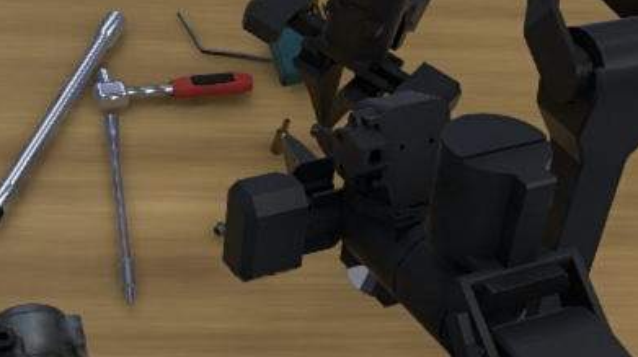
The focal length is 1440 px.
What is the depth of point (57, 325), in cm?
89.7
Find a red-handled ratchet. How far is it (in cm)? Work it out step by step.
Pixel: (209, 87)
Edges: (93, 88), (252, 88)
Size in pixels = 252 - 93 = 159 px
True size ≈ 15.0 cm
Distance from the camera = focal length * true size / size in pixels = 1440 * 15.0 / 159 = 135.8 cm
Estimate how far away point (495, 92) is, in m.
1.40
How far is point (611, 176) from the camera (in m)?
0.93
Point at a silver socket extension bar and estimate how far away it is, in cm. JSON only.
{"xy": [111, 126], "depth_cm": 126.7}
